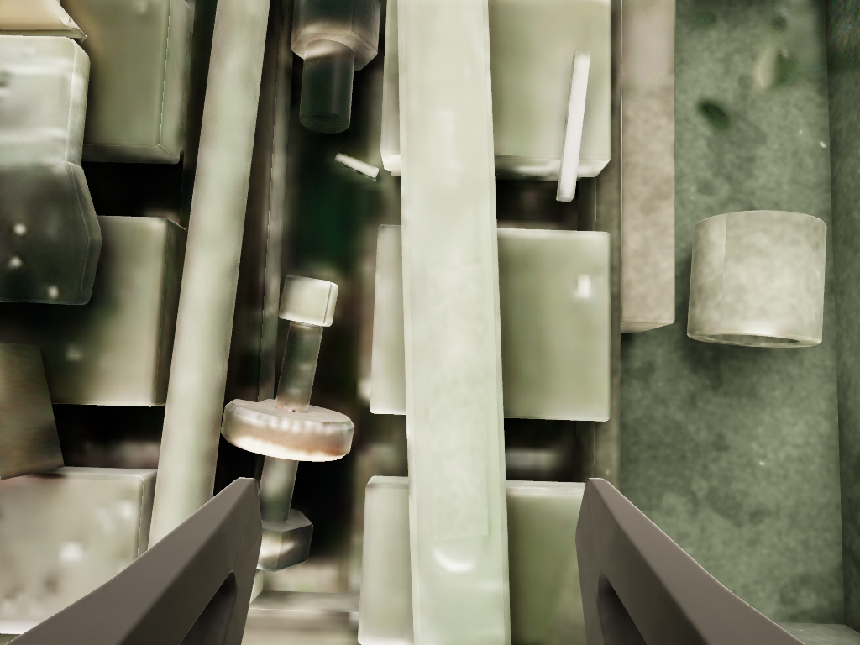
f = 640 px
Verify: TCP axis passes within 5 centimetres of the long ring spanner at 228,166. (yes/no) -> No
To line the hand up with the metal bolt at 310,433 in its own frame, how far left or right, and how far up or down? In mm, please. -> Move the gripper 27 millimetres left and 16 millimetres down.
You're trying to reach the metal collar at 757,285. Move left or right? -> The answer is right.
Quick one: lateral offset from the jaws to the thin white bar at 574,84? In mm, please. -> It comes to 35 millimetres right.
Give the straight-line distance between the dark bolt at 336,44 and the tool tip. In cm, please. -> The gap is 12.8 centimetres.
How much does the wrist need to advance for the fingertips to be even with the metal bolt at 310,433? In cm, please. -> Estimated 3.9 centimetres.
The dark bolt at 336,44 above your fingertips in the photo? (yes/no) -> Yes.
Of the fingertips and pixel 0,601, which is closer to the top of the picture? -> The fingertips are closer to the top edge than pixel 0,601.
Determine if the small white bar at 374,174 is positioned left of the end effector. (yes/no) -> Yes
